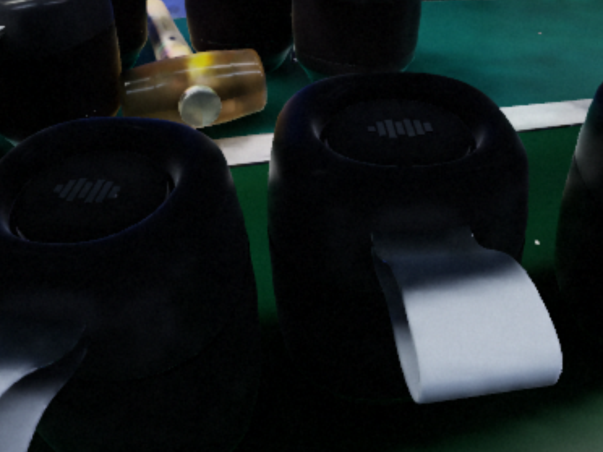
The z-distance from the camera to point <201, 263> is 0.201 meters.
The scene depth at point <569, 391> is 0.298 meters.
Point <543, 156> is at a depth of 0.480 meters.
As for point <292, 211> and point <576, 81>, the farther away is point <576, 81>.
The actual distance between point <576, 81> and point <292, 211> is close to 0.483 meters.
The nearer to the camera, of point <587, 17> and point <203, 302>, is point <203, 302>.
